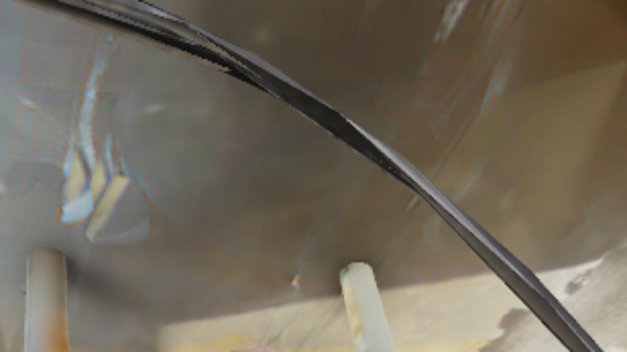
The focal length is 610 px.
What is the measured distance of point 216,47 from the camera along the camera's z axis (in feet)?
0.152

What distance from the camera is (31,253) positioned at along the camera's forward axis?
23.6cm

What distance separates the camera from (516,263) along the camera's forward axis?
0.048 metres

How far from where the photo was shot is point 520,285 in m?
0.046

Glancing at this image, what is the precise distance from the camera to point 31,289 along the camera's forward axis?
0.731ft

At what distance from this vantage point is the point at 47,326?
0.210 meters
